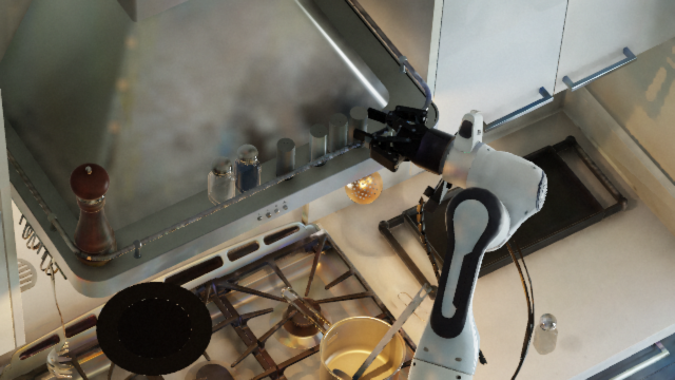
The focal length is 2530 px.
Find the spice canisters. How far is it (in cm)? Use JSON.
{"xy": [317, 131], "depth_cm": 445.7}
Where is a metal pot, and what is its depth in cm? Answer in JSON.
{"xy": [345, 341], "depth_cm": 515.7}
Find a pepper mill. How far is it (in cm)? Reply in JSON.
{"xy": [94, 239], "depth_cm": 430.7}
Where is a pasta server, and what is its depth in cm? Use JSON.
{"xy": [52, 369], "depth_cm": 475.6}
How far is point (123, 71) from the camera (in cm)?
432.2
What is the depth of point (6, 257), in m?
4.398
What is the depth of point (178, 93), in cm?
438.2
